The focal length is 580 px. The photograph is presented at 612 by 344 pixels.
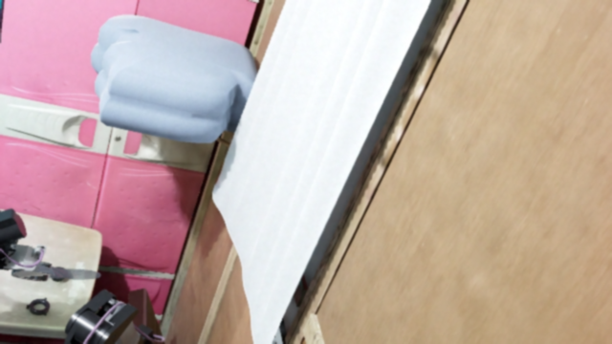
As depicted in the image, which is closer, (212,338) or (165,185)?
(212,338)

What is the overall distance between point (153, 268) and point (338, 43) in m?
1.50

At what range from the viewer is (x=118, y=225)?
2117mm

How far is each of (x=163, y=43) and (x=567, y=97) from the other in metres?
1.17

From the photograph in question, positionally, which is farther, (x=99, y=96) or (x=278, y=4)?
(x=278, y=4)

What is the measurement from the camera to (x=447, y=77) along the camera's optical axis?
0.79 metres

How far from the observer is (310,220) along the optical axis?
3.356 feet

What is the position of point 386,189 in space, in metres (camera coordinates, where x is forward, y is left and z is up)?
(0.882, -0.122, -0.027)

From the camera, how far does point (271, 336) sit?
1.12 m

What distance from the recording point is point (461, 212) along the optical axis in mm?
696

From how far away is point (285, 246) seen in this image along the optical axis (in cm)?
114.1

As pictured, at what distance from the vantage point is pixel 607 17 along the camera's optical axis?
54.5cm

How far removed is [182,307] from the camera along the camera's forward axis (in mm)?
2188

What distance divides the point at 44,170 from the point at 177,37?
718mm

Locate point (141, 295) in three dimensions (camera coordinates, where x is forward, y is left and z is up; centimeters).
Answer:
(189.3, 53.5, -40.2)

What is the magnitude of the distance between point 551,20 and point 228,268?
1.22m

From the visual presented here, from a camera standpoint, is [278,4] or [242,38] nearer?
[278,4]
